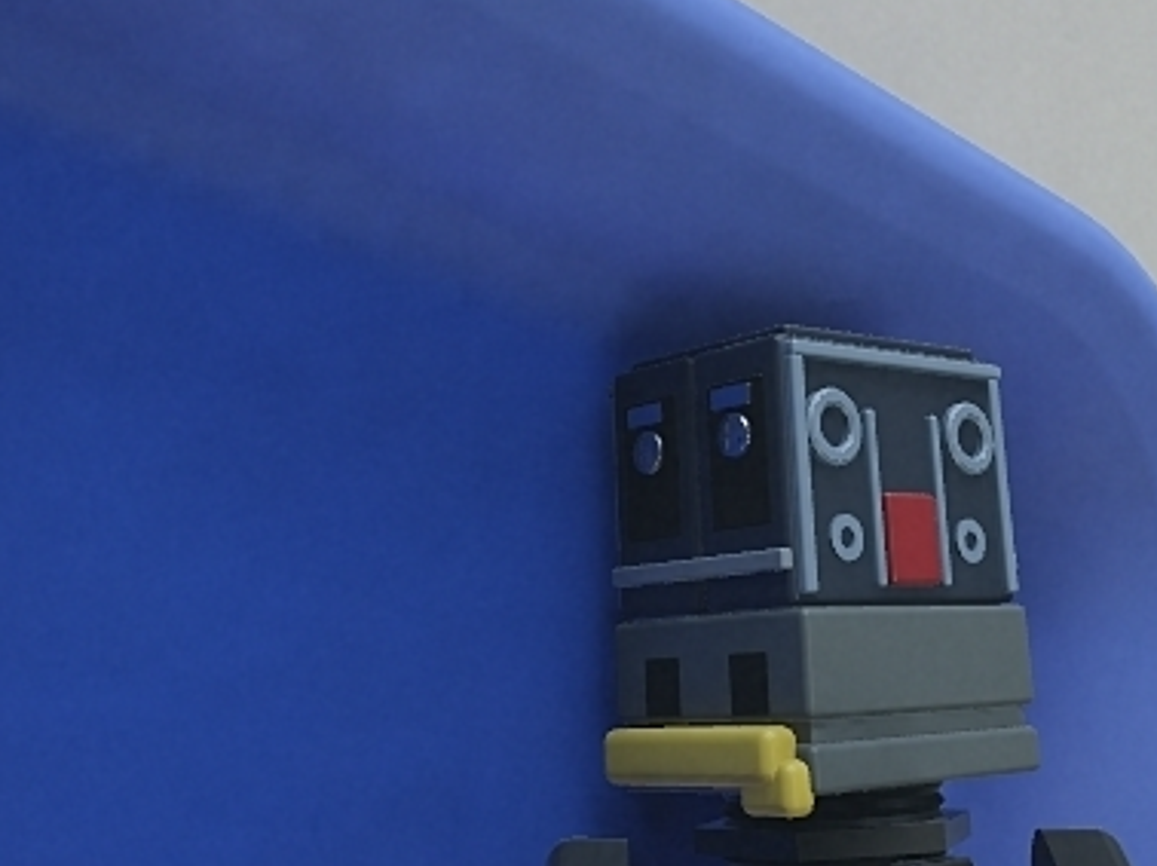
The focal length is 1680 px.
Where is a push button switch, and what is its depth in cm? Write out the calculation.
Location: (883, 552)
Edges: (615, 700), (1033, 700)
Span in pixels = 1033 − 615 = 418 px
Physical span ≈ 4.1 cm
Distance from the camera = focal length × physical span / span in pixels = 1680 × 4.1 / 418 = 16.5 cm
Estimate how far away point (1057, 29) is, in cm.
25.9
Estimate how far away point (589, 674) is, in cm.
16.5
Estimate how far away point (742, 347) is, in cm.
15.8
